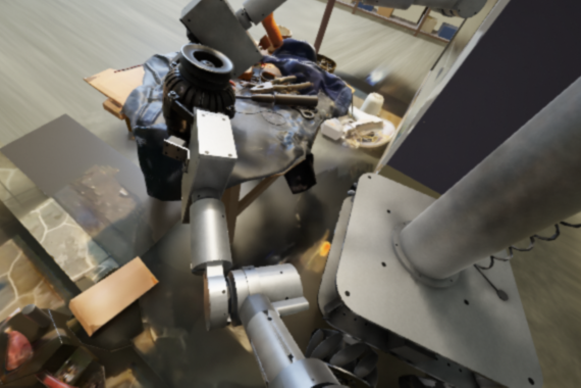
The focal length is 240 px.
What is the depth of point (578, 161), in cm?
34.6
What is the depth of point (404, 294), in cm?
59.2
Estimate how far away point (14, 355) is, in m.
0.566
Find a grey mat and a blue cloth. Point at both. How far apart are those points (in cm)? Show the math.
Grey mat: pixel (112, 190), depth ≈ 91.9 cm
Blue cloth: pixel (295, 51), depth ≈ 80.5 cm
Offset in the image plane ≈ 82.3 cm
Depth offset = 91.9 − 80.5 = 11.4 cm
Distance = √(offset in the image plane² + depth offset²) = √(82.3² + 11.4²) = 83.1 cm
